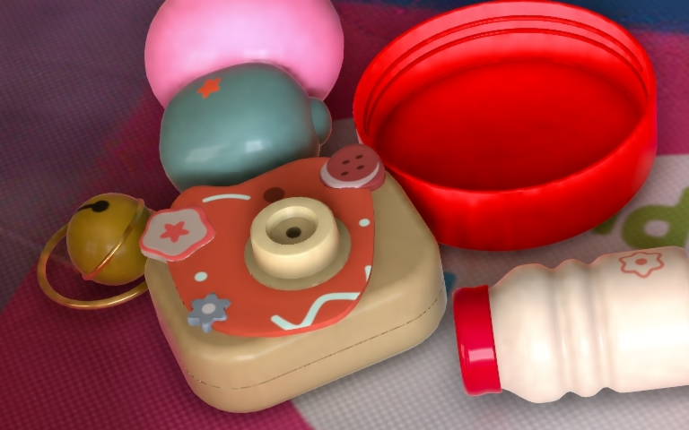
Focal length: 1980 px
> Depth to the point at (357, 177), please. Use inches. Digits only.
15.8
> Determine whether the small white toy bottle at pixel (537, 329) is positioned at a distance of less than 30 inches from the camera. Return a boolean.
true
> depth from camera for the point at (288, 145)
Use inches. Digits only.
16.3
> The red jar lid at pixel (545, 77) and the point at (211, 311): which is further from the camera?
red jar lid at pixel (545, 77)
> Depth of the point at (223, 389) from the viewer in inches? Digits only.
15.1
